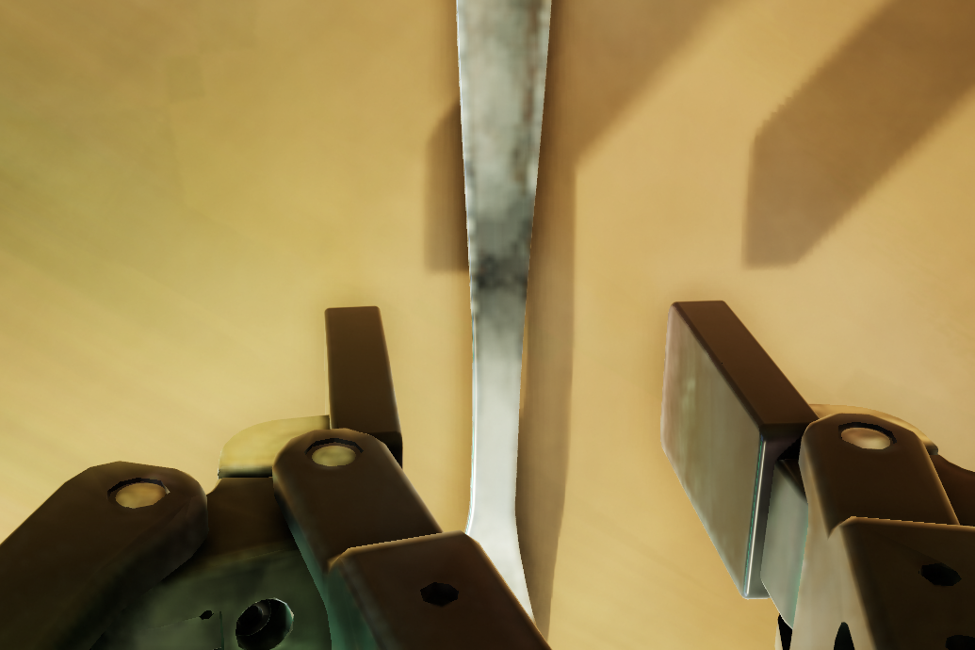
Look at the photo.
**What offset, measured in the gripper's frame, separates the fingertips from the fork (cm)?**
Left by 0.1cm / up by 4.0cm / forward by 1.1cm.

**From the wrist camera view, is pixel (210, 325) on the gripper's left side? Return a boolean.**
True

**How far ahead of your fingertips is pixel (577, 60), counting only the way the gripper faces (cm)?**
1.7cm.

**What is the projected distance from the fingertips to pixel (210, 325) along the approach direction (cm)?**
1.7cm.

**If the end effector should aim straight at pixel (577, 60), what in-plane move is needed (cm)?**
Right by 0.9cm / up by 3.8cm.

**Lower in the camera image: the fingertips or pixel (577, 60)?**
The fingertips.

